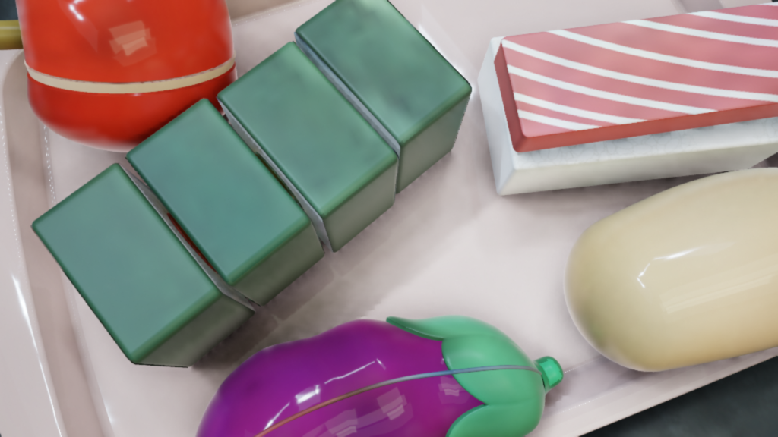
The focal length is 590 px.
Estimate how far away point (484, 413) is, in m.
0.12
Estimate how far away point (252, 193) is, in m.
0.12
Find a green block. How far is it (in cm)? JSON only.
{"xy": [184, 172], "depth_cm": 12.3}
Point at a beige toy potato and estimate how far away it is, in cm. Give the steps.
Position in the image: (648, 284)
Opposite edges: (663, 191), (695, 364)
Size in pixels = √((695 - 663)² + (364 - 191)²) = 176 px
Actual size ≈ 3.8 cm
Depth = focal length · actual size / size in pixels = 590 · 3.8 / 176 = 12.7 cm
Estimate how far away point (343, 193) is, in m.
0.12
